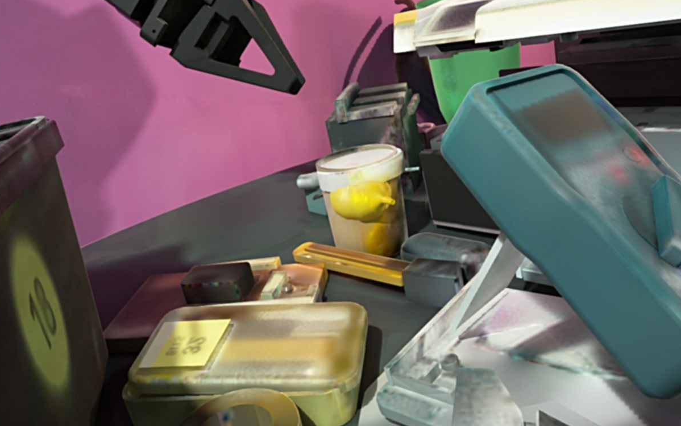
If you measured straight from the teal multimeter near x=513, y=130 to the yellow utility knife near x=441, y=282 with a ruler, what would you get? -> A straight line from the teal multimeter near x=513, y=130 to the yellow utility knife near x=441, y=282 would be 5.5 inches long.
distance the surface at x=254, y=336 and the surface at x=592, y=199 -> From the surface at x=254, y=336 to the surface at x=592, y=199 it is 6.6 inches.
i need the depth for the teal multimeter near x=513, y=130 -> As far as I can tell, the teal multimeter near x=513, y=130 is 7.4 inches from the camera.
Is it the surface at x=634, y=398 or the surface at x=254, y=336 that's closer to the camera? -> Comparing the surface at x=634, y=398 and the surface at x=254, y=336, the smaller distance from the camera belongs to the surface at x=634, y=398.
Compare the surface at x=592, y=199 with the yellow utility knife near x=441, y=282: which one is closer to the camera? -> Between the surface at x=592, y=199 and the yellow utility knife near x=441, y=282, the lens is nearest to the surface at x=592, y=199.
